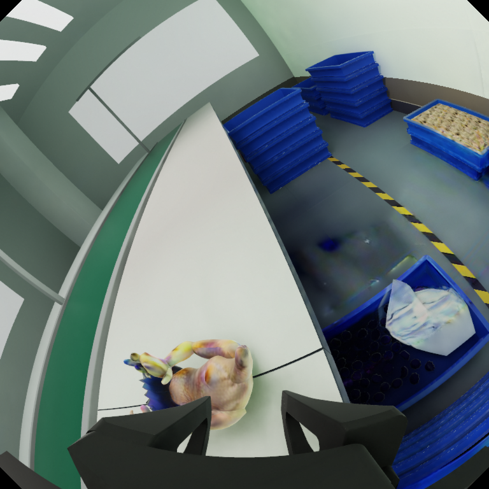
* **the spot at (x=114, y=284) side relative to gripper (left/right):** Left
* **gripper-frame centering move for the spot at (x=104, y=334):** Left 266 mm, then down 51 mm
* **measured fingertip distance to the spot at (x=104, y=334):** 373 mm
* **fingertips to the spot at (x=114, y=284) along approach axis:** 339 mm
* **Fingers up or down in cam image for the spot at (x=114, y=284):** Up
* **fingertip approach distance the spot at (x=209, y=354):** 70 mm
